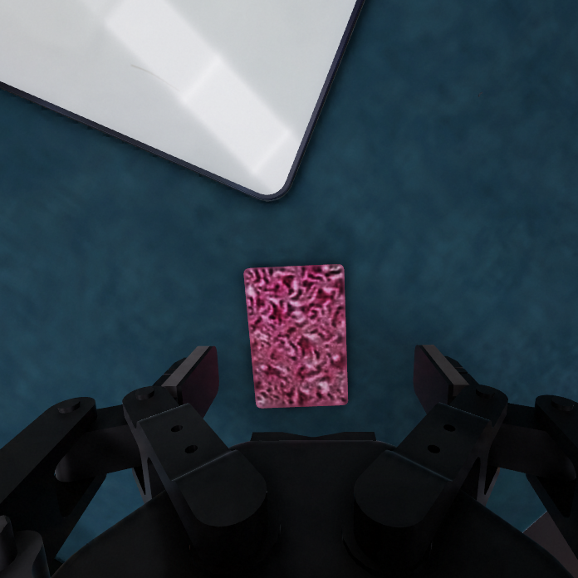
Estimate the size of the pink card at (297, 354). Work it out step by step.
Physical size ≈ 8.7 cm
Opposite edges: (293, 265), (300, 406)
Size in pixels = √((300 − 293)² + (406 − 265)²) = 141 px
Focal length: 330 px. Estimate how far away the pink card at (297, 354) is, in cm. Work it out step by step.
Depth = focal length × physical size ÷ size in pixels = 330 × 8.7 ÷ 141 = 20.4 cm
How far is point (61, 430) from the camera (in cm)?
8.3
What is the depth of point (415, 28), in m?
0.165
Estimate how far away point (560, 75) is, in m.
0.168
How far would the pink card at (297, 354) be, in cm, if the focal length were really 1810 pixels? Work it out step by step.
Depth = focal length × physical size ÷ size in pixels = 1810 × 8.7 ÷ 141 = 111.7 cm
